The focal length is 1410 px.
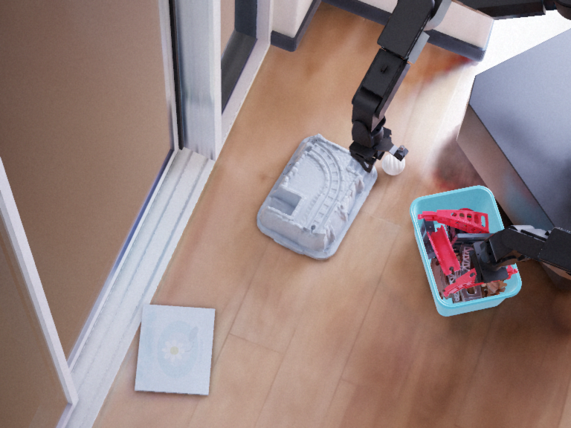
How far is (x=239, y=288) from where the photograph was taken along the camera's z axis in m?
3.637

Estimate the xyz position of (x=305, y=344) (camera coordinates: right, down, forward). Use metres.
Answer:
(0.052, 0.331, 3.580)

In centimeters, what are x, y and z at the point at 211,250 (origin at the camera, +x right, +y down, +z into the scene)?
(-19.3, 9.4, 367.9)

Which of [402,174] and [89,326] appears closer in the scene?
[89,326]

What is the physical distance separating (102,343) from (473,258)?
0.955 metres

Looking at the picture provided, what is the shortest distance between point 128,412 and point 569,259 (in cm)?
115.9

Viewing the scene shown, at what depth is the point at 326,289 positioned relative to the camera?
3.645m

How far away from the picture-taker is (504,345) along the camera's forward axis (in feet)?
11.807

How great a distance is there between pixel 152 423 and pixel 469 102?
3.733 feet

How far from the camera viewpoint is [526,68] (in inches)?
143.80

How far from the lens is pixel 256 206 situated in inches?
147.06

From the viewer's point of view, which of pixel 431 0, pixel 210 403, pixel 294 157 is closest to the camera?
pixel 431 0

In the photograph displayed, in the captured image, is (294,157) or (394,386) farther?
(294,157)

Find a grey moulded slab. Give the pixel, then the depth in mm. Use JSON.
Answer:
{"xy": [294, 201], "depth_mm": 3699}

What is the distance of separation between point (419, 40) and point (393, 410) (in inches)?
36.30

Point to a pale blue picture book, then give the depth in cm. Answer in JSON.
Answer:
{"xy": [180, 339], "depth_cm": 356.2}

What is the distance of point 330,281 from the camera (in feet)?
11.989

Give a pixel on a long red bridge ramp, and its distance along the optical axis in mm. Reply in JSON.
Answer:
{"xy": [443, 218], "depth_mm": 3608}

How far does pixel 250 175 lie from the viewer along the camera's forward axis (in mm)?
3773

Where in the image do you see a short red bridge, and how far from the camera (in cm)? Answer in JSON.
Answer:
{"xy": [444, 244], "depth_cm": 362.2}

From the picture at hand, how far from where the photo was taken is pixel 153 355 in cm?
354.2

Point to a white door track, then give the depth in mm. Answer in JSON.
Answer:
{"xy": [98, 360], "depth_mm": 3539}
